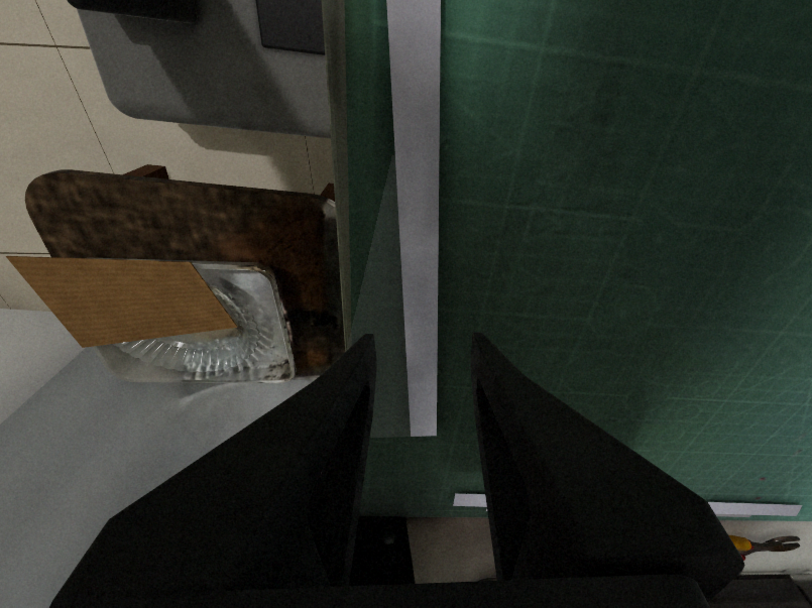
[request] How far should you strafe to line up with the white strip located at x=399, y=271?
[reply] left 10 mm
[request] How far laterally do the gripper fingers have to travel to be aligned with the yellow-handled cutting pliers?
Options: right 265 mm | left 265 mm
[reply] right 265 mm
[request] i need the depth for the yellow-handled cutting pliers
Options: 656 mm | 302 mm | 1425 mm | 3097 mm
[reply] 302 mm
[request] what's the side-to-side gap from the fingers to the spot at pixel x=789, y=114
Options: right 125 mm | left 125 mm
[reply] right 125 mm
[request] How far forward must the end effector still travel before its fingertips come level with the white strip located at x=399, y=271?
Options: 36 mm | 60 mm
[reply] 36 mm
